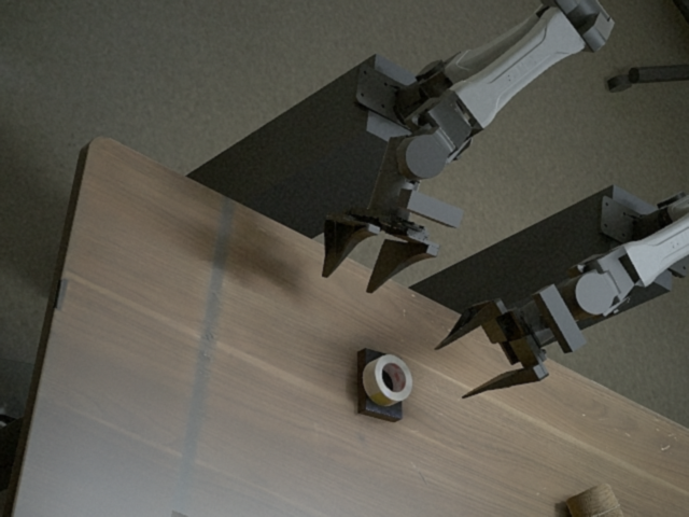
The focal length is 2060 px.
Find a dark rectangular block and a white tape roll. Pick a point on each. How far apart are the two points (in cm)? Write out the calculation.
Dark rectangular block: pixel (387, 411), depth ≈ 285.2 cm
White tape roll: pixel (383, 395), depth ≈ 282.5 cm
Difference in the image plane ≈ 2.5 cm
Depth difference = 285.2 - 282.5 = 2.7 cm
Straight-line distance = √(difference in the image plane² + depth difference²) = √(2.5² + 2.7²) = 3.7 cm
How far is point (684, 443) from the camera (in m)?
3.250
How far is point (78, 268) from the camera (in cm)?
263.0
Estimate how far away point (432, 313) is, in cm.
299.8
